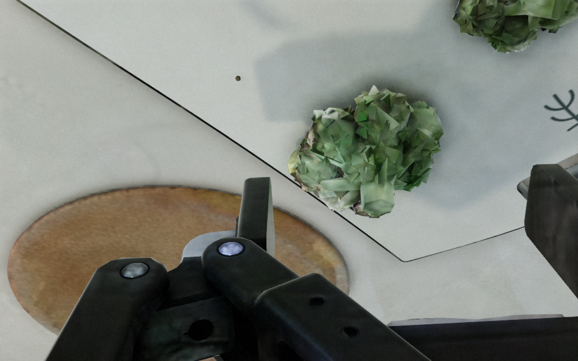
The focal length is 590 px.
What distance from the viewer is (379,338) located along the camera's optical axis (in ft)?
0.277

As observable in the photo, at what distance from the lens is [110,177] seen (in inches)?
10.53

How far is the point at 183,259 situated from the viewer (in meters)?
0.127

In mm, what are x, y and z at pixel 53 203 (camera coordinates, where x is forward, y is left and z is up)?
(280, 112, -11)

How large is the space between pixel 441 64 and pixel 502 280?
0.178m

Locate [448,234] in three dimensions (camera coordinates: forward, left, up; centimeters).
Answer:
(29.0, -7.9, -2.7)

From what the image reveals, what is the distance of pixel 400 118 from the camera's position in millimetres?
205

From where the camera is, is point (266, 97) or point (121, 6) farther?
point (266, 97)

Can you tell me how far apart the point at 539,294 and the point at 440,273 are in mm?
70

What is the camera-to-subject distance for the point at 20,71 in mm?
222

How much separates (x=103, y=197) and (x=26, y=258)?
70mm

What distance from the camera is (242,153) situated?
0.844ft

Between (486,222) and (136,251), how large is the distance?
0.575ft

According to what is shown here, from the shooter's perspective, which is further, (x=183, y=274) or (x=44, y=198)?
(x=44, y=198)

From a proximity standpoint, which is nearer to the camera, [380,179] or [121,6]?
[121,6]

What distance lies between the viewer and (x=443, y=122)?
0.764 ft

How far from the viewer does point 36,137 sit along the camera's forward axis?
247 mm

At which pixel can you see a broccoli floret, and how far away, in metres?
[395, 149], 0.211 metres
